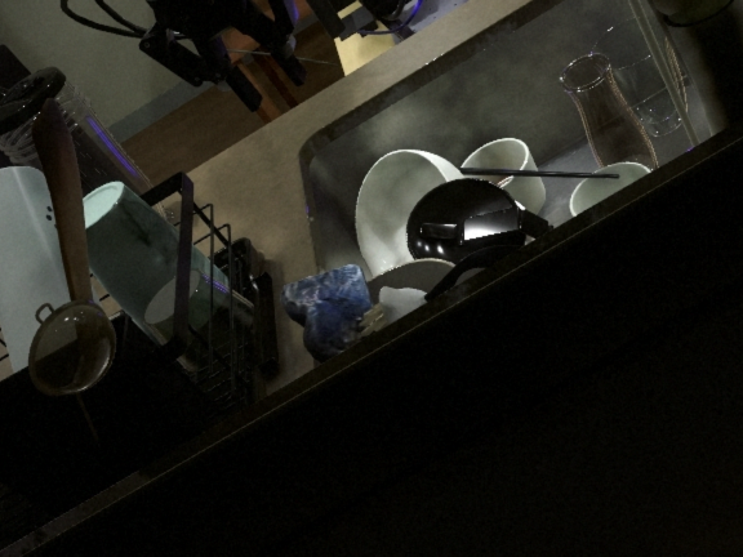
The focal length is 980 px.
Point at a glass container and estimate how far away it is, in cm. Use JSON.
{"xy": [599, 117], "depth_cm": 100.0}
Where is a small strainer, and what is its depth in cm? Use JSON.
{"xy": [56, 346], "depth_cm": 64.9}
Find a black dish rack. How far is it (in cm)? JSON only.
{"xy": [232, 373], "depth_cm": 75.6}
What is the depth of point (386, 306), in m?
0.688
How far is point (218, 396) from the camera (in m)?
0.825
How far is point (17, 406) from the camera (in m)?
0.772
